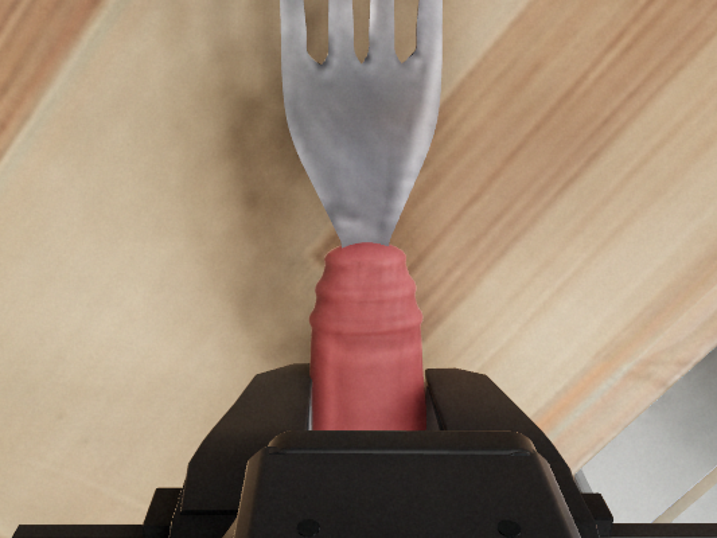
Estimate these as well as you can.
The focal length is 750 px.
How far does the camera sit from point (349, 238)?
It's about 12.5cm away.

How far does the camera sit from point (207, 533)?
It's about 9.0cm away.

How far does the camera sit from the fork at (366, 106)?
It's about 12.3cm away.

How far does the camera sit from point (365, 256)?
It's about 12.3cm away.

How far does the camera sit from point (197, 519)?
It's about 9.2cm away.

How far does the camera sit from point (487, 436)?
It's about 7.0cm away.

